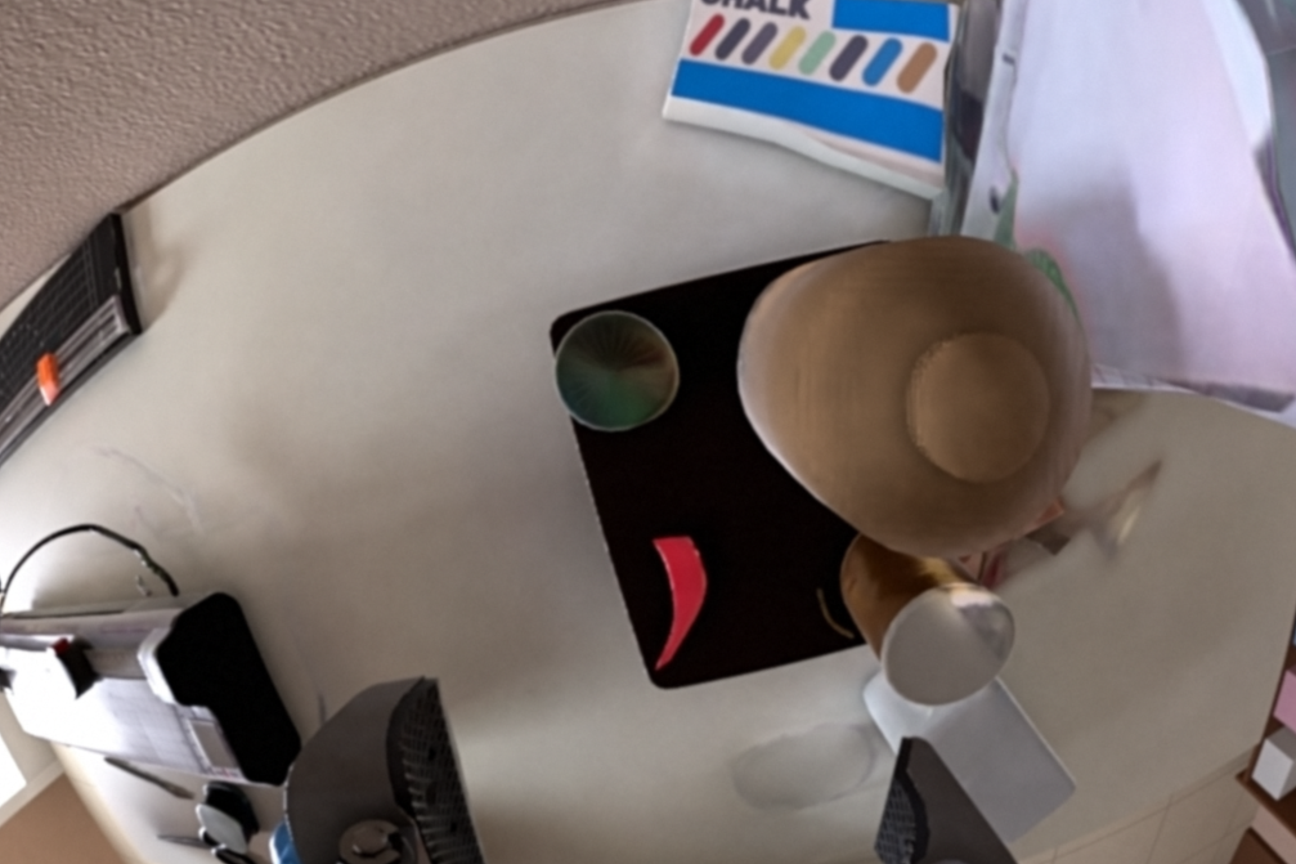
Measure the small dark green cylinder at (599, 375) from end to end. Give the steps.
True size ≈ 3.5 cm
Edges: (556, 390), (671, 351)
Size in pixels = sqrt((671 - 556)^2 + (390 - 351)^2) = 121 px
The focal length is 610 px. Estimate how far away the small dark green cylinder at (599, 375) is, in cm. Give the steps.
Depth = focal length * true size / size in pixels = 610 * 3.5 / 121 = 17.6 cm
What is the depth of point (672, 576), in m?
0.217
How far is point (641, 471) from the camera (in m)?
0.215
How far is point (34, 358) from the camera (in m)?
0.268
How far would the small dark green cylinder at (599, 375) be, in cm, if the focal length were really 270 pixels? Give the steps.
Depth = focal length * true size / size in pixels = 270 * 3.5 / 121 = 7.8 cm
